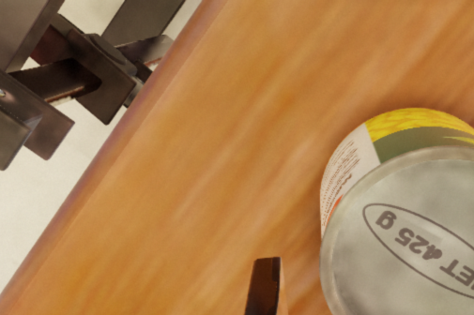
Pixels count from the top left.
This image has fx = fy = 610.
> pointing line of jaws within 20 mm of the point at 299,183
nope
> How far does the hand have to reach forward to get level with the point at 299,183 (millimeters)?
53
> If the end effector wanted to touch the point at 2,55, how should it shift along each of its own axes (millimeters)? Use signs: + is left and up and forward.
144, 47, 61
> Quick one: lateral offset from the jaws to the point at 8,155 (millimeters)? Positive means left.
124
> How much should the hand move up or down, in its own frame, to line up with the point at 8,155 (millimeters)? Count up as positive.
23
